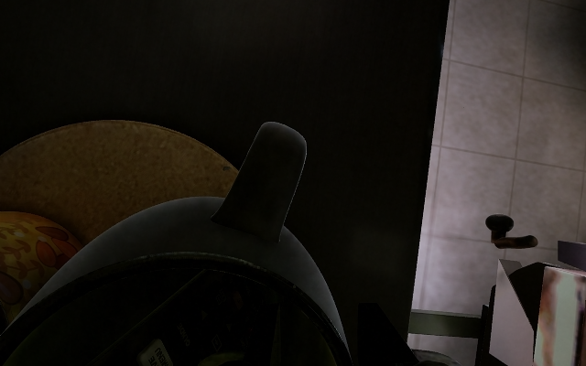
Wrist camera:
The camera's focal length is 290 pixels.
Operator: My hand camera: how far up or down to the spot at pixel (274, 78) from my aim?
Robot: Shift 120 mm up to line up.
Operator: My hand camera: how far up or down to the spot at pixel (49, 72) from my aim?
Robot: Shift 116 mm up to line up.
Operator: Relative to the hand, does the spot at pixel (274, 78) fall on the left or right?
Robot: My answer: left.
